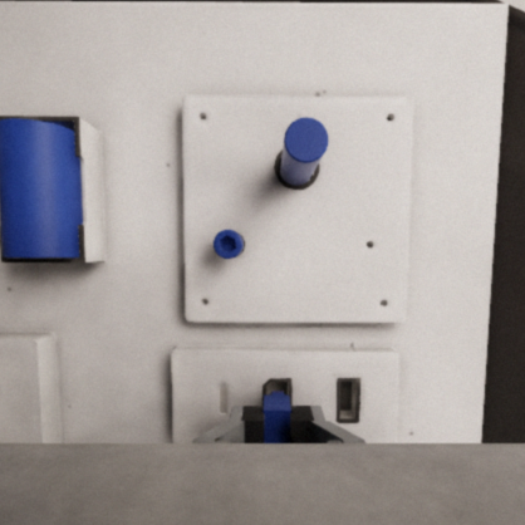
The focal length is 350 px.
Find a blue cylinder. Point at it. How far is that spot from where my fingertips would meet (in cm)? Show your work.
Where the fingertips would meet: at (276, 419), depth ≈ 16.3 cm
Blue cylinder: at (308, 133), depth ≈ 12.8 cm
Ahead = object depth − fingertip depth = 12.8 − 16.3 = -3.5 cm
Right of the fingertips ≈ 1.1 cm
Down from the fingertips ≈ -11.8 cm
Total distance = √(ahead² + right² + down²) = √((-3.5)² + 1.1² + (-11.8)²) = 12.4 cm
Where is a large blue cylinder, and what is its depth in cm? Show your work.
Location: (53, 166)
Edges: (36, 120), (44, 258)
Apparent span = √((44 − 36)² + (258 − 120)²) = 138 px
Real span ≈ 5.7 cm
Distance from the camera = focal length × real span ÷ apparent span = 350 × 5.7 ÷ 138 = 14.5 cm
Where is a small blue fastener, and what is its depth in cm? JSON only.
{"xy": [226, 241], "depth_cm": 15.8}
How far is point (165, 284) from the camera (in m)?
0.184
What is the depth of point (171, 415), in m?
0.191
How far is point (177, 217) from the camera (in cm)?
18.1
